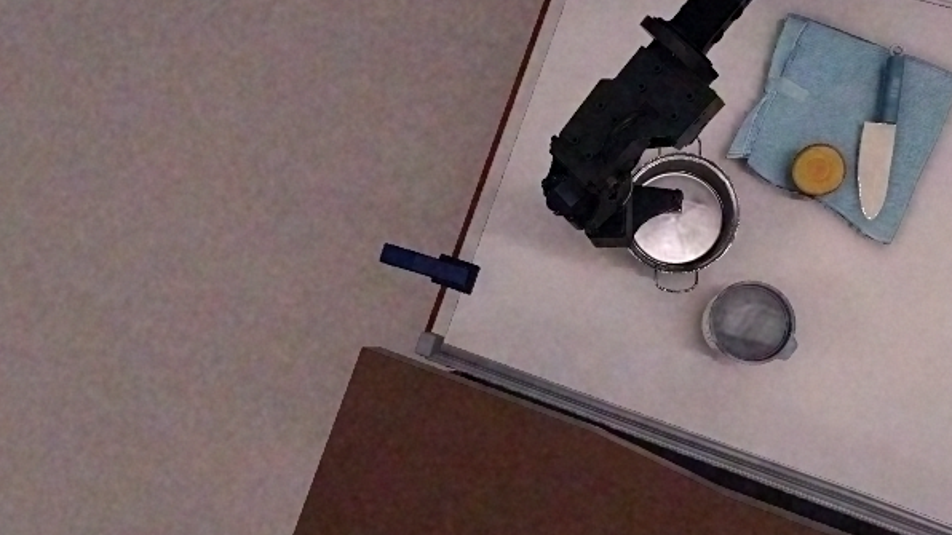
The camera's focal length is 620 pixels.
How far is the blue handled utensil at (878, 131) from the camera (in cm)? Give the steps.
Actual size: about 14.8 cm
Endpoints: (866, 218), (890, 46)
Size in pixels = sqrt((890 - 866)^2 + (218 - 46)^2) = 174 px
Distance from the camera = focal length * actual size / size in pixels = 620 * 14.8 / 174 = 52.7 cm
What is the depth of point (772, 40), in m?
0.565
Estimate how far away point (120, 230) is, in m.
1.417
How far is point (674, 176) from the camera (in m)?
0.533
